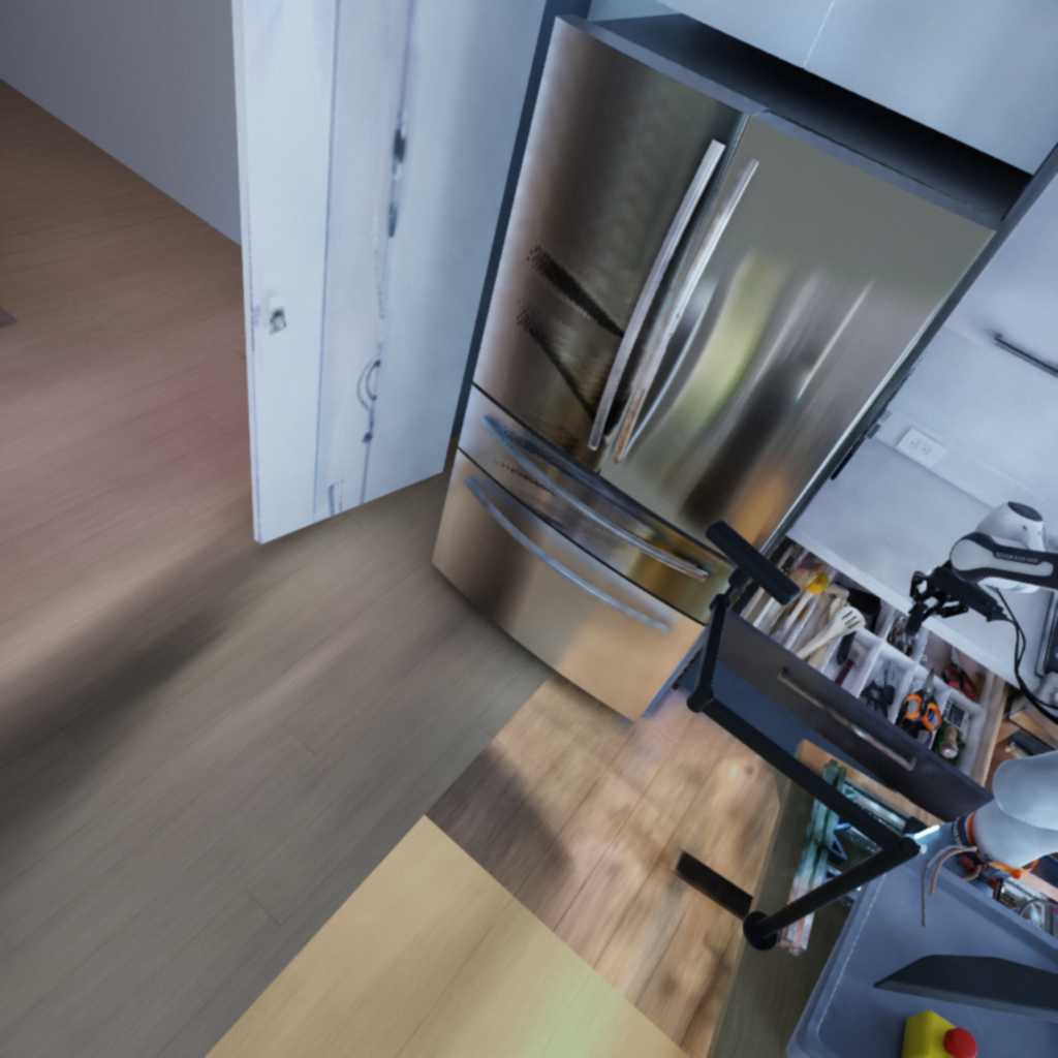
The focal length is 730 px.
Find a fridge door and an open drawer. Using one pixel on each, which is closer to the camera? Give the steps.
Fridge door: at (783, 394), depth ≈ 151.3 cm
Open drawer: at (787, 690), depth ≈ 172.9 cm
Compare the depths: 151.3 < 172.9
Closer to the camera: fridge door
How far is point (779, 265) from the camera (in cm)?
138.1
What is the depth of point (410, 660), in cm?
241.1
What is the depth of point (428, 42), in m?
1.71
